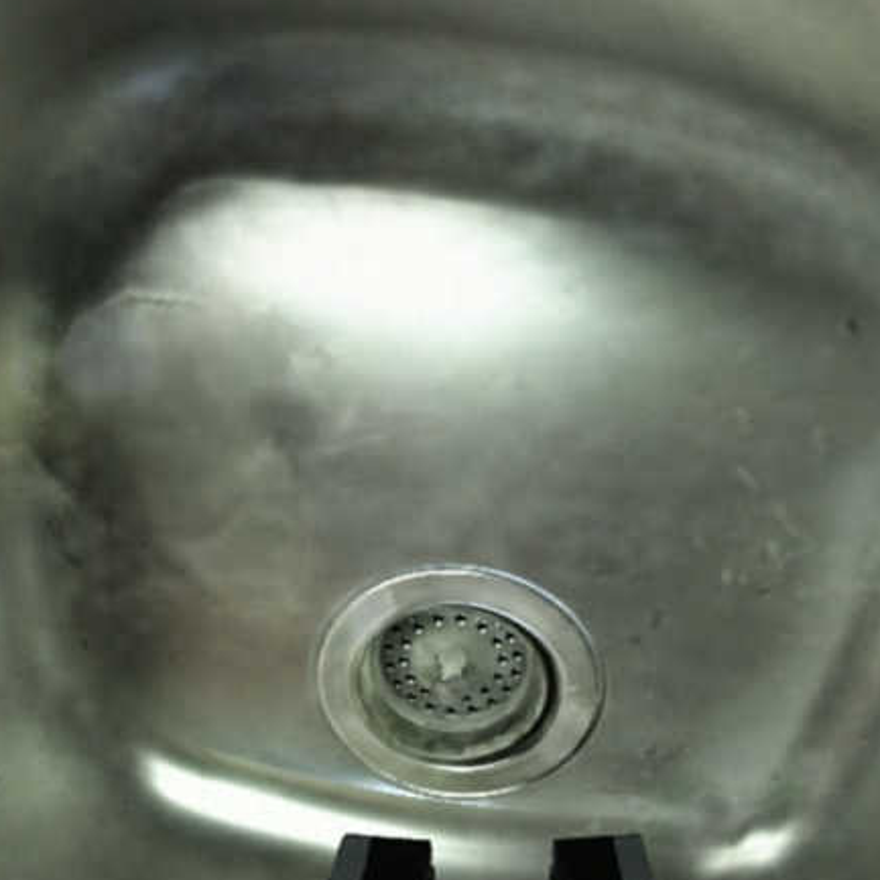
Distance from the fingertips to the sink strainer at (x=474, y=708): 18.0cm.
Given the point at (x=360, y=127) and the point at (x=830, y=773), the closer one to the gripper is the point at (x=360, y=127).
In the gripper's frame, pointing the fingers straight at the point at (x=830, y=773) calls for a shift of 16.3cm to the right and 11.6cm down.
